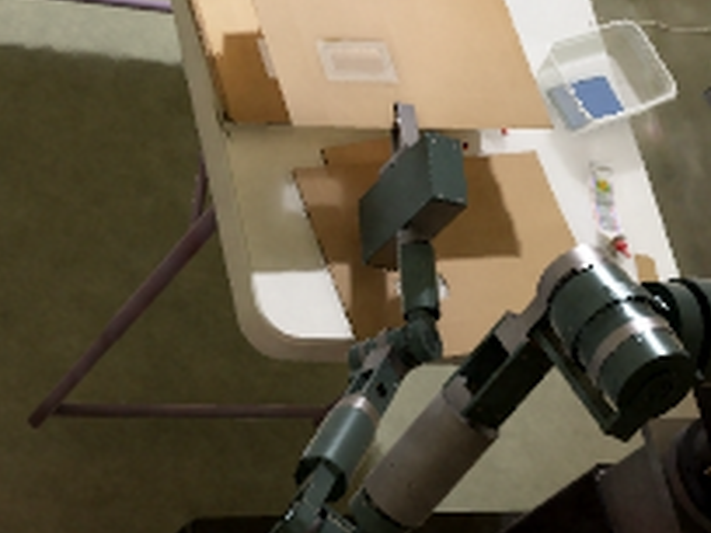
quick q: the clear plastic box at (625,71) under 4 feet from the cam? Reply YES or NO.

NO

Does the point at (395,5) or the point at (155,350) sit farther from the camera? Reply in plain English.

I think the point at (155,350).

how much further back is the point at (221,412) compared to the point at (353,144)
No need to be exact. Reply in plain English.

Approximately 2 feet.

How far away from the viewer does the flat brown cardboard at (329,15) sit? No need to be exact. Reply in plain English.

It's about 7 feet away.

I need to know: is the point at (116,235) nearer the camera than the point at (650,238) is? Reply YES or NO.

NO

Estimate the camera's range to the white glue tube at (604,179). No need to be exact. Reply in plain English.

8 feet.

